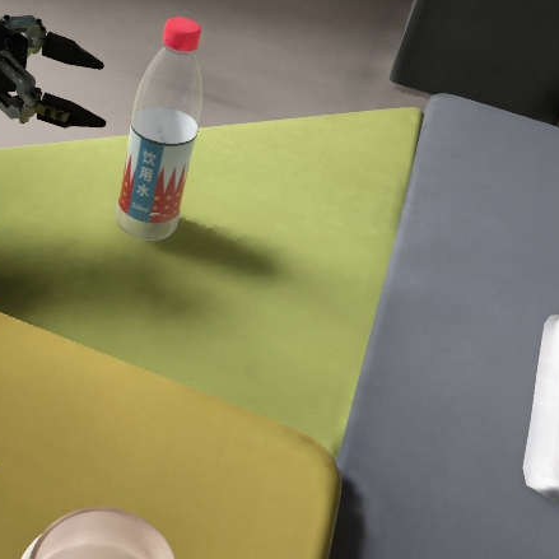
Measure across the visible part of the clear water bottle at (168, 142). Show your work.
Real span ≈ 6.2 cm
Edge pixels: (129, 135), (193, 148)
Span in the image = √((193 − 129)² + (148 − 135)²) = 65 px
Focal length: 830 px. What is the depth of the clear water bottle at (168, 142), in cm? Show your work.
Distance = focal length × real span ÷ span in the image = 830 × 6.2 ÷ 65 = 79.2 cm
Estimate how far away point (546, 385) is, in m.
0.78
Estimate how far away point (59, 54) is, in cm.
79.4
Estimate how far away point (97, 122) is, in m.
0.72
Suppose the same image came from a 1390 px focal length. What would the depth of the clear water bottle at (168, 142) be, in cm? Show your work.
Distance = focal length × real span ÷ span in the image = 1390 × 6.2 ÷ 65 = 132.6 cm
